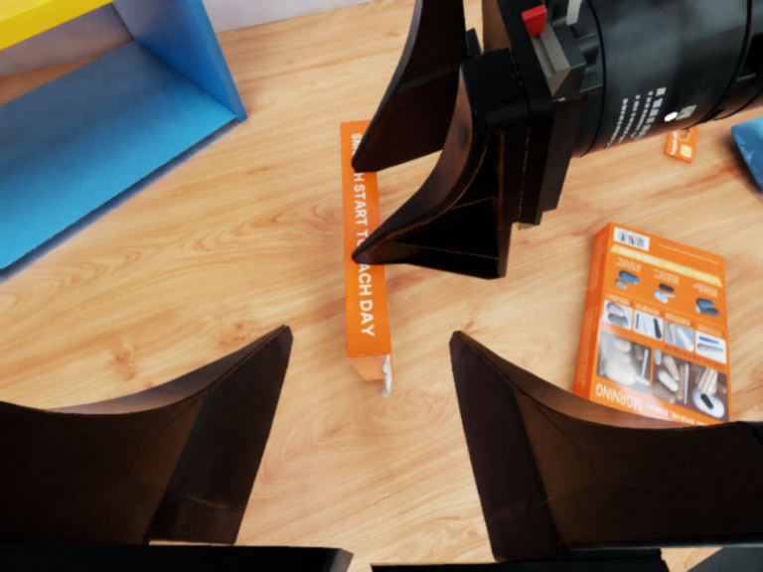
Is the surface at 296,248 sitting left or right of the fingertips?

For the surface at 296,248, it's left.

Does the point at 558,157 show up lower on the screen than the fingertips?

No.

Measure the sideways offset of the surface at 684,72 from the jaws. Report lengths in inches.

Around 3.9in right.

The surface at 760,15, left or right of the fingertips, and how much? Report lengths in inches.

4.5in right, more or less.

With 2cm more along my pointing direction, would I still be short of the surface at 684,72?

Yes.

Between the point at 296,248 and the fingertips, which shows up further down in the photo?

In the photo, the fingertips appear further down.

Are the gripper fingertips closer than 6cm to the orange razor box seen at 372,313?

Yes.

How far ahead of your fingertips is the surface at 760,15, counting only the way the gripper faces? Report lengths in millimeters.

39mm or so.

